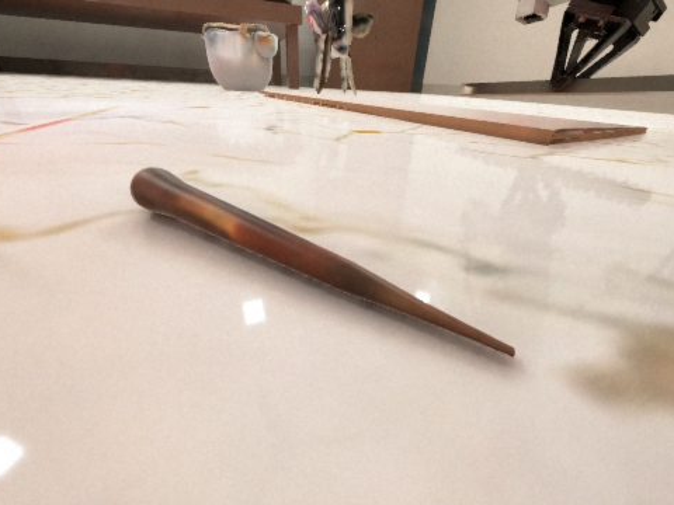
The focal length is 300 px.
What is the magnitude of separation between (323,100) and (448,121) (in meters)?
0.292

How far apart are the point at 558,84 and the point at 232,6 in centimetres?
167.3

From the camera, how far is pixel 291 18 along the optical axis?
1.539 m

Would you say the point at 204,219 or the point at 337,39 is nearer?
the point at 204,219

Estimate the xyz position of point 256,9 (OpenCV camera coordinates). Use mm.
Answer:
(-402, -1213, 1481)

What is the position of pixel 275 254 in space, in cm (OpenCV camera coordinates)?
(-1.4, 0.1, 6.9)

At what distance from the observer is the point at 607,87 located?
0.325 metres

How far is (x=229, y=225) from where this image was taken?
7.5 centimetres

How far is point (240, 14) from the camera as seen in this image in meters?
1.475

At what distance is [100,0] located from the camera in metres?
1.319

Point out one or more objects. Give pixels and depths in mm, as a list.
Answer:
- reddish-brown rod (219, 216): 76 mm
- whitish-grey rounded container (228, 63): 956 mm

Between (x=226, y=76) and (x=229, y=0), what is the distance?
0.801 metres

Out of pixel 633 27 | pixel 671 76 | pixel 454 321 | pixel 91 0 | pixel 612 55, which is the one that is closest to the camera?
pixel 454 321

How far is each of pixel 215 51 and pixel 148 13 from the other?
3.218ft

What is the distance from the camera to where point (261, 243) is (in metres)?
0.070

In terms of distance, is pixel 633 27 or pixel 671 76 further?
pixel 633 27

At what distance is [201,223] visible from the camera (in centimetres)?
8.0

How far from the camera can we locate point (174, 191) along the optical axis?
0.279ft
